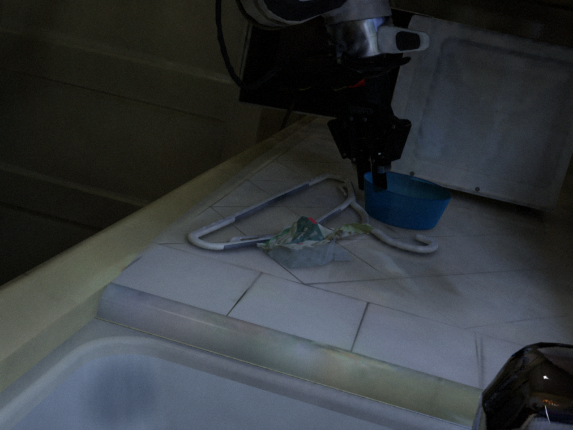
Q1. How much further from the lens than the blue plastic bowl @ 397,209 is the spot at 253,129? Report lengths in m.
A1. 0.89

Q2. Which is at less depth: the white plastic hanger @ 193,238 or the spot at 83,186?
A2. white plastic hanger @ 193,238

Q3. How far are the crumpled plastic bag @ 310,251 and the white plastic hanger @ 193,238 from each other? Report lengths in m.
A3. 0.12

Q4. Is the crumpled plastic bag @ 310,251 out past 0.91 m from the camera?
A4. No.

Q5. the depth at the spot at 50,111? Report lengths in m.
A5. 1.92

Q6. So how far away from us is the spot at 532,311 in this picture? Report lengths in m.
A6. 0.74

